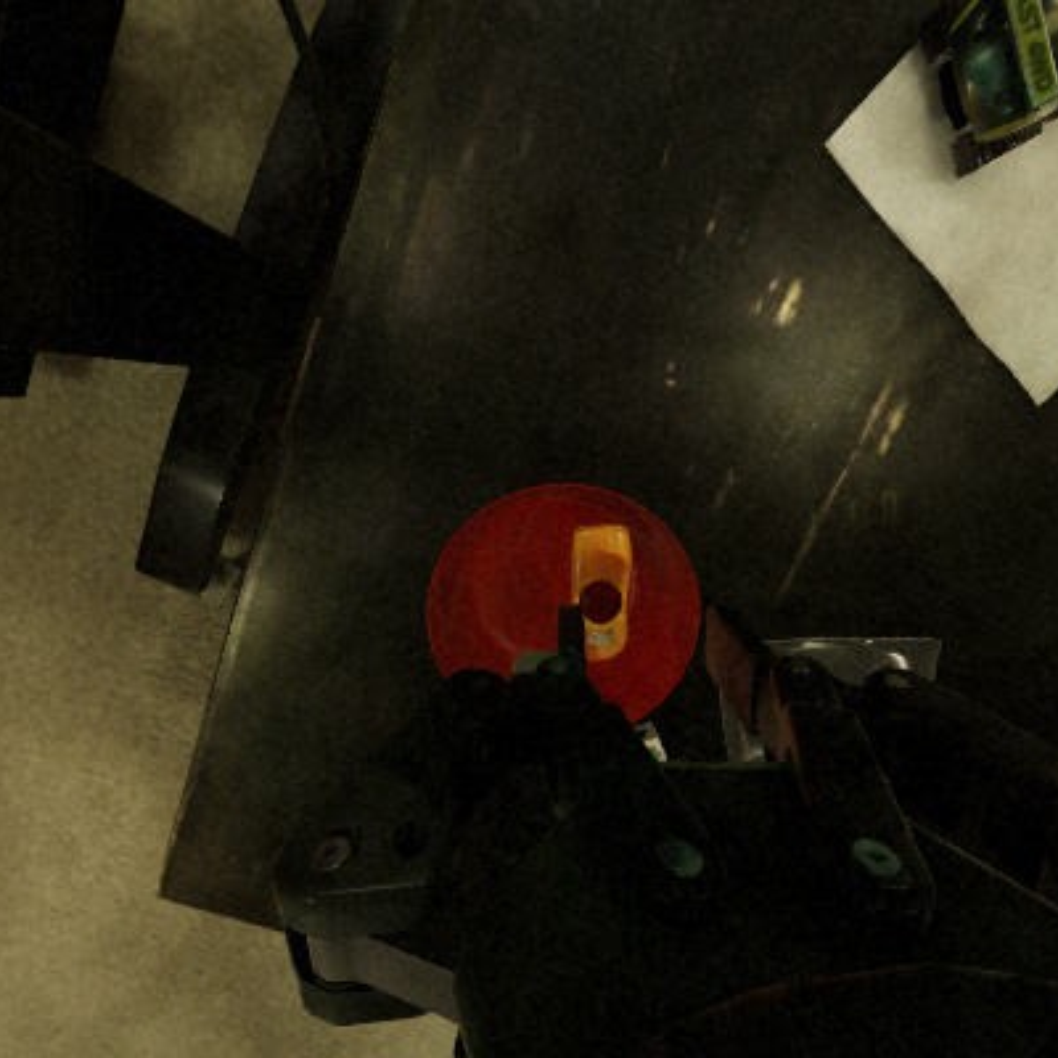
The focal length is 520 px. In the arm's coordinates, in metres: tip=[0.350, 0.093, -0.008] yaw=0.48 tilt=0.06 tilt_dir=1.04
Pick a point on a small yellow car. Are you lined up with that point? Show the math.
Small yellow car: at (591, 548)
Going straight down, the gripper lands at: (603, 558)
Offset right in the image ≈ -0.006 m
Offset up in the image ≈ 0.004 m
Image right, in the arm's axes = (cos(yaw), sin(yaw)) = (cos(0.48), sin(0.48)) = (0.887, 0.462)
Image up, in the arm's axes = (-sin(yaw), cos(yaw)) = (-0.462, 0.887)
Move = offset right × image right + offset up × image up = -0.006 × (0.887, 0.462) + 0.004 × (-0.462, 0.887) = (-0.007, 0.001) m
Target = tip + move = (0.350, 0.093) + (-0.007, 0.001) = (0.343, 0.094) m
Distance to move = √((-0.007)² + 0.001²) = 0.007 m
Lined up (within 0.02 m)? 0.007 < 0.02, so yes
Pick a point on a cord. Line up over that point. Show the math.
Cord: at (329, 160)
Going straight down, the gripper lands at: (603, 558)
Offset right in the image ≈ -0.160 m
Offset up in the image ≈ 0.229 m
Image right, in the arm's axes = (cos(yaw), sin(yaw)) = (cos(0.48), sin(0.48)) = (0.887, 0.462)
Image up, in the arm's axes = (-sin(yaw), cos(yaw)) = (-0.462, 0.887)
Move = offset right × image right + offset up × image up = -0.160 × (0.887, 0.462) + 0.229 × (-0.462, 0.887) = (-0.248, 0.129) m
Target = tip + move = (0.350, 0.093) + (-0.248, 0.129) = (0.102, 0.222) m
Distance to move = √((-0.248)² + 0.129²) = 0.280 m
Already lined up (within 0.02 m)? 0.280 ≥ 0.02, so no
